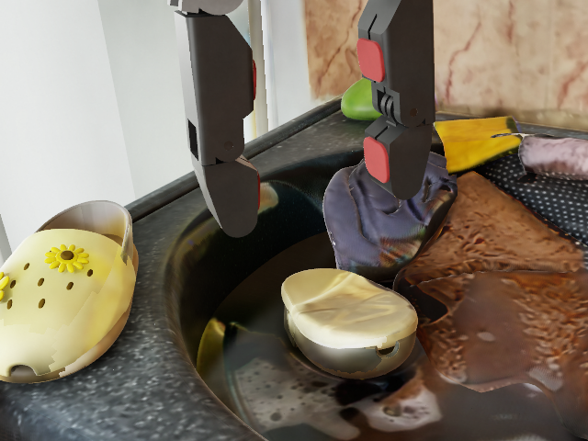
1. How much distance lies between the yellow cloth at (480,149) and the yellow clog at (79,310), point to point?
44.5 centimeters
2. For this image, is the camera closer to the spot at pixel (59,310) or not, when compared with the spot at pixel (546,19)?
Yep
3. Report the point-to-point distance between the spot at pixel (399,25) and the spot at pixel (131,16).
71.1 centimeters
4. Which has more distance from the camera: the yellow cloth at (480,149) or the spot at pixel (131,16)?
The spot at pixel (131,16)
5. The yellow clog at (79,310): less than 20 centimeters from camera?
Nope
6. Any idea how far the spot at pixel (545,7) is from the spot at pixel (207,59)?
45.1 centimeters
7. Distance from camera to the spot at pixel (191,190) minus distance to the spot at pixel (207,59): what is it?
22.6 centimeters
